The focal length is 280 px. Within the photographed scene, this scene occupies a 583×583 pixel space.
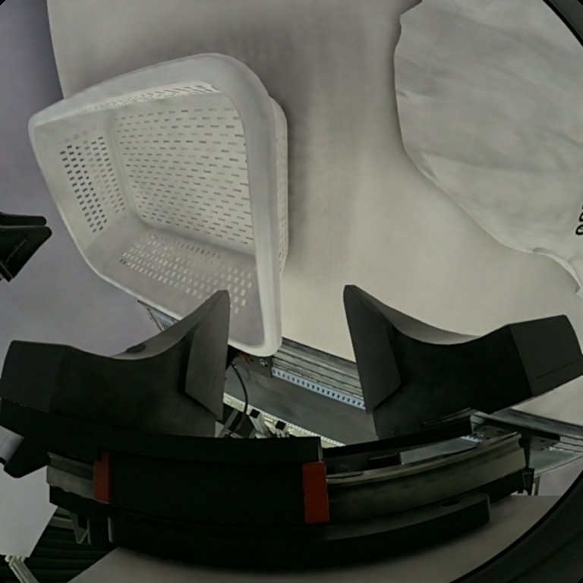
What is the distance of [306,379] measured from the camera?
1.729 ft

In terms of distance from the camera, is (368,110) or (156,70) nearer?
(156,70)

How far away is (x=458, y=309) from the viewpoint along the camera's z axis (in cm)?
26.6

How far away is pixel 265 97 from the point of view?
0.111m

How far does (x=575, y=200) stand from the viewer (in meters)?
0.115

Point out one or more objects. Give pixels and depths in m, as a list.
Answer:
- white plastic basket [269, 250]: 0.175 m

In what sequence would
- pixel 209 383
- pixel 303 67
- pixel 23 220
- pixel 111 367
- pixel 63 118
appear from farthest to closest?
pixel 23 220, pixel 63 118, pixel 303 67, pixel 209 383, pixel 111 367

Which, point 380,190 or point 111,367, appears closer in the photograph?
point 111,367

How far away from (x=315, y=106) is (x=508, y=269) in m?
0.224

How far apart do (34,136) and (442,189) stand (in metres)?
0.442

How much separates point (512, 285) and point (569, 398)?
272 millimetres

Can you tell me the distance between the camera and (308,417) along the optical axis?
2.305 feet

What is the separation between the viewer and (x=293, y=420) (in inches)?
30.66

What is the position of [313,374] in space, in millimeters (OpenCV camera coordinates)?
(41, 152, 499)

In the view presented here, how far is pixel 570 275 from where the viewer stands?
17.2 centimetres

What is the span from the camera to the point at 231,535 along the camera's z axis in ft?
0.078

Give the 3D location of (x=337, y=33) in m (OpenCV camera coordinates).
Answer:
(0.033, -0.187, 0.142)

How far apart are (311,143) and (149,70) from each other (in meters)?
0.145
